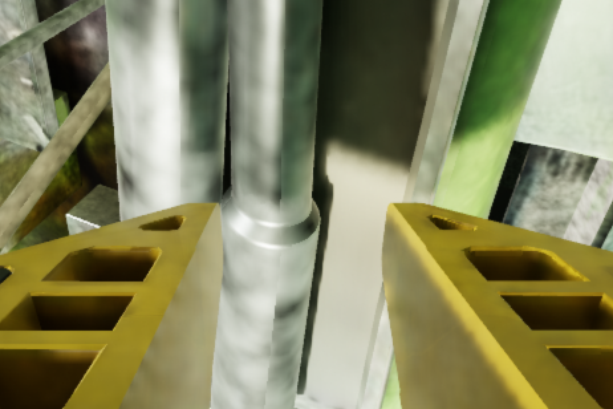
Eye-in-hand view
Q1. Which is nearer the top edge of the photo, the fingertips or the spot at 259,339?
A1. the fingertips

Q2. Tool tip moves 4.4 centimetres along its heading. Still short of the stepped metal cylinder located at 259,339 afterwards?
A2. no

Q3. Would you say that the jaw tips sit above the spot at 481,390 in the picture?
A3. yes

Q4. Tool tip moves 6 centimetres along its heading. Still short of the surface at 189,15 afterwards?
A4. no

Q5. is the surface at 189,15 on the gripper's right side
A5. no

